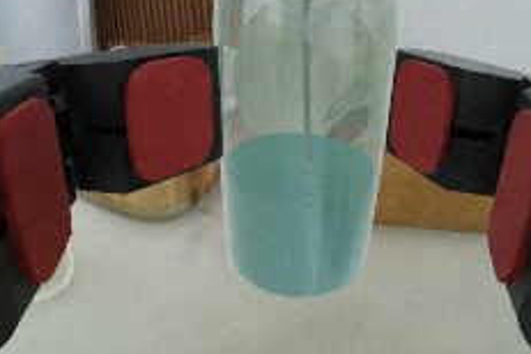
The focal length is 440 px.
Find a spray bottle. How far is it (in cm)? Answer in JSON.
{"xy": [311, 65], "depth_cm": 11.3}
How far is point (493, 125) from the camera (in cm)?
11.5
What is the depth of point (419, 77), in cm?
12.6
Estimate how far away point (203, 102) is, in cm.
12.6
